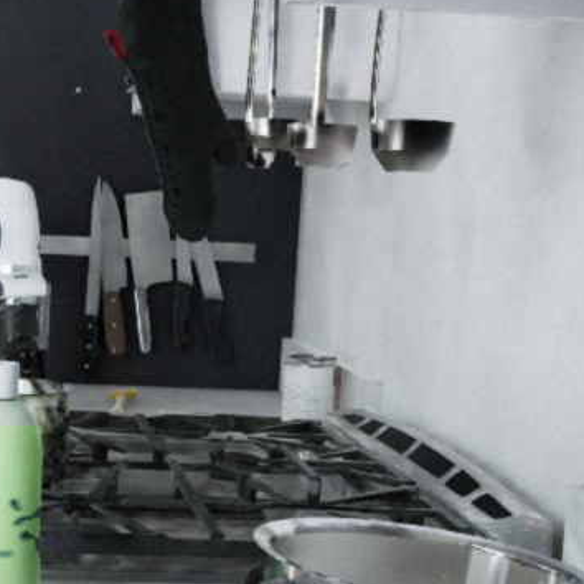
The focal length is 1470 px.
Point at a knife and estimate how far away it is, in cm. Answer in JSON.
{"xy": [94, 249], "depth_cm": 270.7}
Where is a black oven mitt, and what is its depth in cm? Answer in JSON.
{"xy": [167, 37], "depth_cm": 194.4}
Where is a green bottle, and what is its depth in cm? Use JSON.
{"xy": [4, 560], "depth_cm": 114.1}
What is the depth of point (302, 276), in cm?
271.6
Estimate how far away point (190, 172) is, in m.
2.02
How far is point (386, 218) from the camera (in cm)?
211.1
